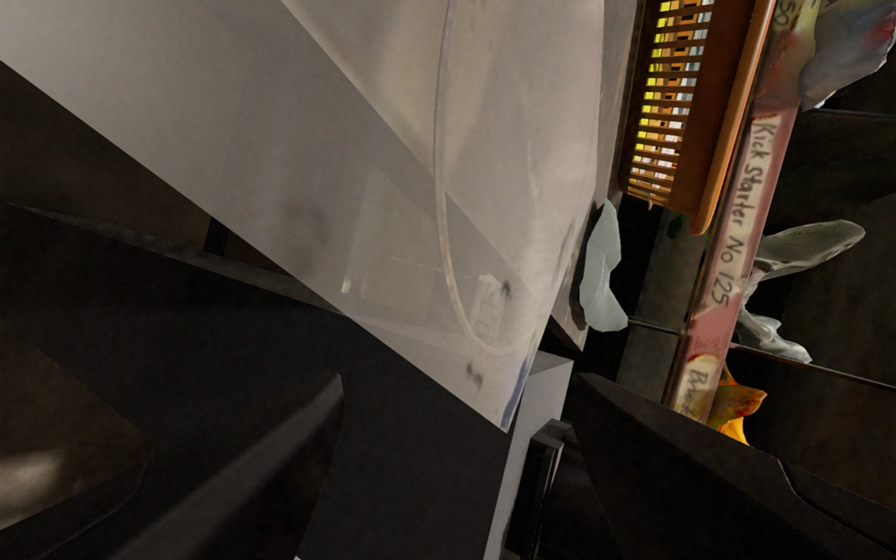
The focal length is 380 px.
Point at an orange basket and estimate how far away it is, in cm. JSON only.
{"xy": [724, 104], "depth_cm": 21.6}
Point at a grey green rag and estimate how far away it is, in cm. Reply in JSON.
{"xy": [605, 232], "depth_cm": 21.3}
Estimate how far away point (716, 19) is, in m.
0.20
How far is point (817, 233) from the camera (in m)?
0.35
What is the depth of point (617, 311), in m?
0.27
